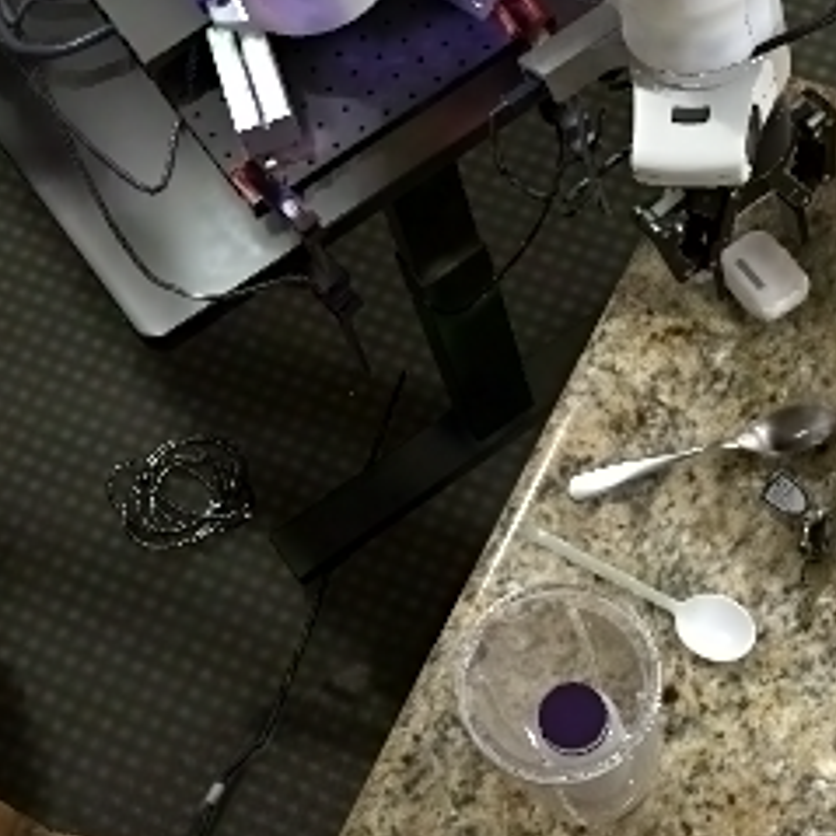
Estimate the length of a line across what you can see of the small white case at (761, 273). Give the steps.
True span: about 5.9 cm
Endpoints: (735, 241), (790, 309)
Apparent span = sqrt((790 - 735)^2 + (309 - 241)^2) = 87 px
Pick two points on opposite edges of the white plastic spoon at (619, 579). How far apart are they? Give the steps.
True span: about 16.4 cm
Endpoints: (521, 530), (751, 645)
Apparent span = sqrt((751 - 521)^2 + (645 - 530)^2) = 257 px
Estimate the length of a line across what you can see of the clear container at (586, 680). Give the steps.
True span: about 10.7 cm
Endpoints: (498, 769), (643, 624)
Apparent span = sqrt((643 - 498)^2 + (769 - 624)^2) = 205 px
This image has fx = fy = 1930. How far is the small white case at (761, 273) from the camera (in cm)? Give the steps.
Depth = focal length * true span / apparent span = 1930 * 5.9 / 87 = 130.9 cm
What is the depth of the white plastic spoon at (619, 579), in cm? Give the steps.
Depth = focal length * true span / apparent span = 1930 * 16.4 / 257 = 123.2 cm
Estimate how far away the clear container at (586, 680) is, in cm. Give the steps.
Depth = focal length * true span / apparent span = 1930 * 10.7 / 205 = 100.7 cm
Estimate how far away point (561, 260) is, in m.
2.406
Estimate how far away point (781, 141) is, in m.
1.118
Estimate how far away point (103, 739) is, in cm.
223.2
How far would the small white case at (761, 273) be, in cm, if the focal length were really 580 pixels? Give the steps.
Depth = focal length * true span / apparent span = 580 * 5.9 / 87 = 39.3 cm
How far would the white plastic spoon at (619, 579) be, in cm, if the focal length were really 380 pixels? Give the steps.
Depth = focal length * true span / apparent span = 380 * 16.4 / 257 = 24.2 cm
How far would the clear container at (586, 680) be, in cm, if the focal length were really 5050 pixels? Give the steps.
Depth = focal length * true span / apparent span = 5050 * 10.7 / 205 = 263.6 cm
